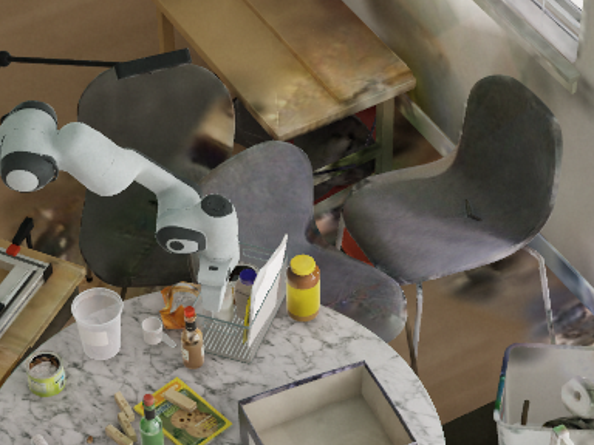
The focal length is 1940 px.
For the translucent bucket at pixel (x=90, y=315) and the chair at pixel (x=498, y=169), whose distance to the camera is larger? chair
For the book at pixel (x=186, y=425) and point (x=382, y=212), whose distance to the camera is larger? point (x=382, y=212)
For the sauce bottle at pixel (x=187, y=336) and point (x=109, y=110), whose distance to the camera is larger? point (x=109, y=110)
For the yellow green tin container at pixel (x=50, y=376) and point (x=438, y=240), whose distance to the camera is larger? point (x=438, y=240)
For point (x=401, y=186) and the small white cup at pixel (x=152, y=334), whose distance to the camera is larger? point (x=401, y=186)
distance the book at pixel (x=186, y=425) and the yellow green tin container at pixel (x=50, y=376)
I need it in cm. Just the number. 33
